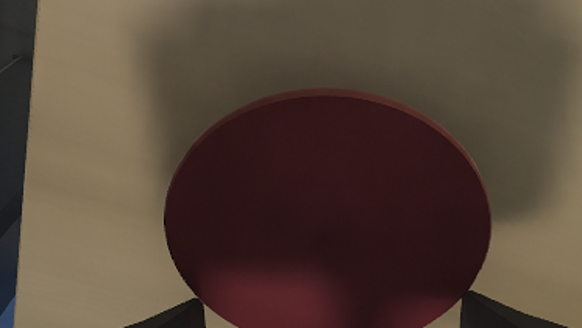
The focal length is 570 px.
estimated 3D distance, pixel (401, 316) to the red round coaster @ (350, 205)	4.5 centimetres
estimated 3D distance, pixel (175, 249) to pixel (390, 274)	6.1 centimetres
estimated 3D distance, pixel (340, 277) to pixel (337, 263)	0.6 centimetres
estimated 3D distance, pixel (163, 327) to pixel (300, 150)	5.4 centimetres
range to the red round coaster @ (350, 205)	15.1 centimetres
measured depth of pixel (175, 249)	16.4 centimetres
